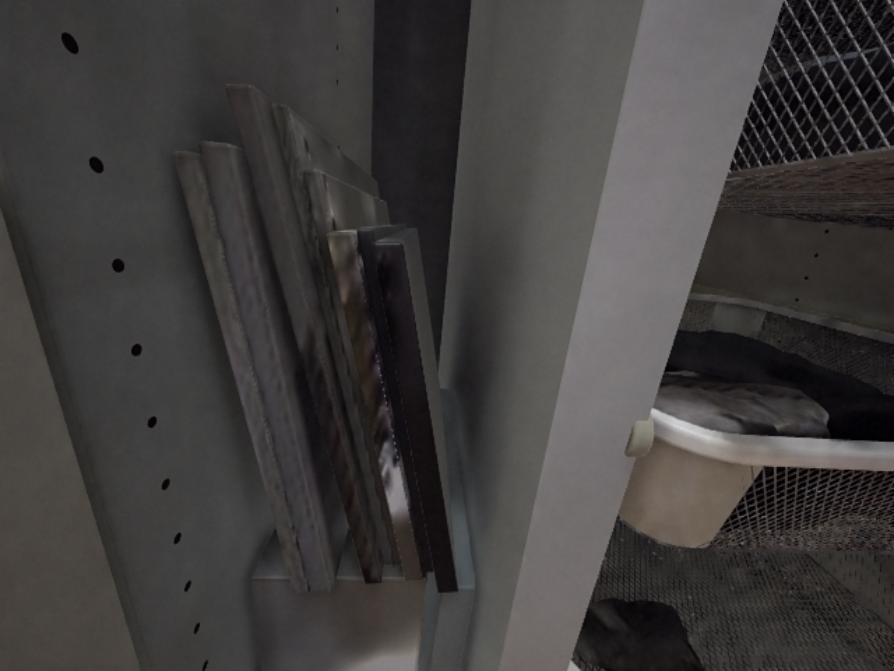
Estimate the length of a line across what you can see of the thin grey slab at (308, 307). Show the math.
Actual size ≈ 29.0 cm
Edge pixels: (245, 83), (382, 568)
Size in pixels = √((382 - 245)² + (568 - 83)²) = 504 px
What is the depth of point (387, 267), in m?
0.158
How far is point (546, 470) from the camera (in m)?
0.137
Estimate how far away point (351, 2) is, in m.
0.403
